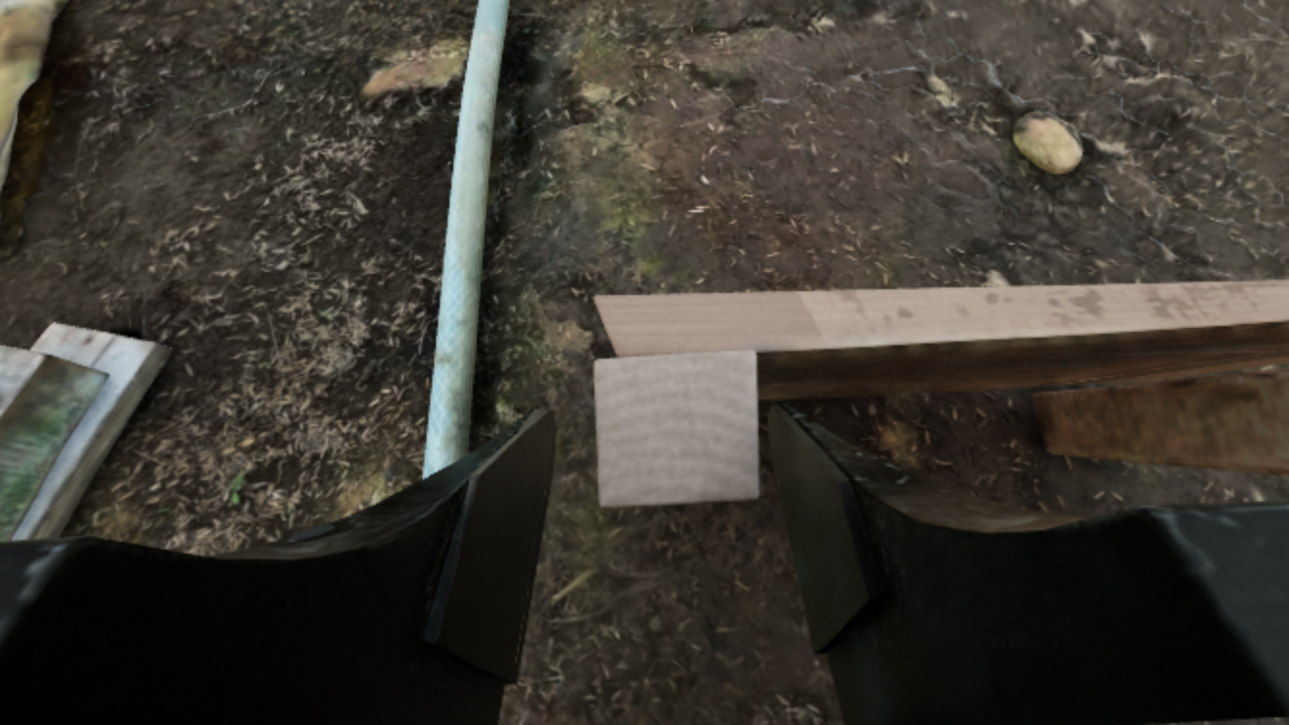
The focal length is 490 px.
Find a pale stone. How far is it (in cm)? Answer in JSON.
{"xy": [1058, 137], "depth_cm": 39.4}
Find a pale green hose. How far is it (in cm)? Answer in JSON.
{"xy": [493, 20], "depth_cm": 40.5}
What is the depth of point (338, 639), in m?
0.06
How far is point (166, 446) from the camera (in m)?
0.33
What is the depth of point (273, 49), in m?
0.46
